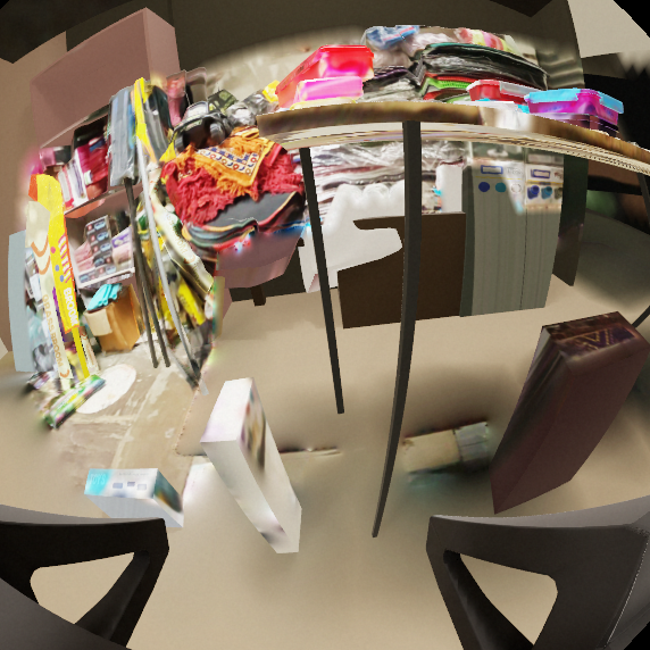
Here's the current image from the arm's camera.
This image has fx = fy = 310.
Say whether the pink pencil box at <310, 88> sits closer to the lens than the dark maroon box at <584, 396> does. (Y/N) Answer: Y
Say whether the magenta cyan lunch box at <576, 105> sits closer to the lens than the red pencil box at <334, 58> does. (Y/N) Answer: N
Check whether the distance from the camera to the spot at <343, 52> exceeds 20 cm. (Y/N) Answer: Y
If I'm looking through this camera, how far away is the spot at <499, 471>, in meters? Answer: about 0.608 m
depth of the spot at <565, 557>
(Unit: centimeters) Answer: about 2.9 cm
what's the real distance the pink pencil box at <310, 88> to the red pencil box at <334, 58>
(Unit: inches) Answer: about 1.9 in
